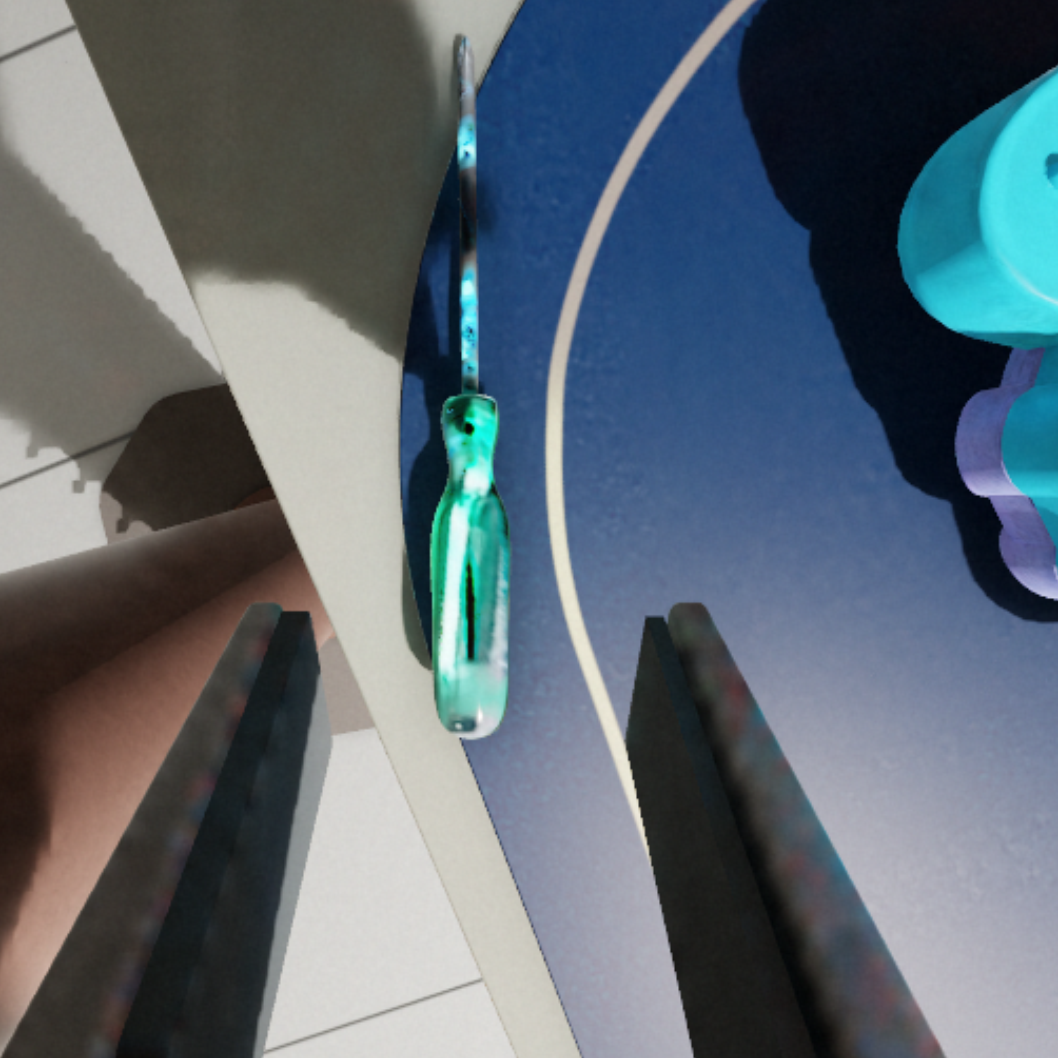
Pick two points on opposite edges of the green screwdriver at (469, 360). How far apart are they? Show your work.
Actual size ≈ 12.9 cm
Opposite edges: (469, 40), (469, 739)
Apparent size = 739 - 40 = 699 px
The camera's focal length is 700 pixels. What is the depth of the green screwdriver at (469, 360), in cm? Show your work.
Distance from the camera = focal length × actual size / apparent size = 700 × 12.9 / 699 = 12.9 cm
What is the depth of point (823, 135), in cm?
13.2
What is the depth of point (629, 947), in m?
0.160
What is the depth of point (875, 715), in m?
0.151
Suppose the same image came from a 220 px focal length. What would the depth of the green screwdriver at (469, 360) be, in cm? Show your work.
Distance from the camera = focal length × actual size / apparent size = 220 × 12.9 / 699 = 4.1 cm
